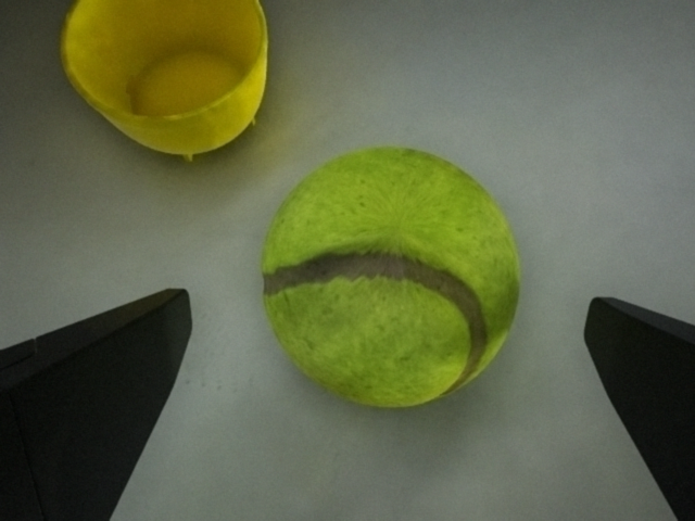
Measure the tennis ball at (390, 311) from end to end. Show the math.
Real span: about 5.7 cm
Edge pixels: (390, 146), (390, 407)
Apparent span = 407 - 146 = 261 px
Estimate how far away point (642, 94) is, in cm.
18.2
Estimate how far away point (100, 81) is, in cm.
16.2
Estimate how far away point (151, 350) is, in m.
0.09
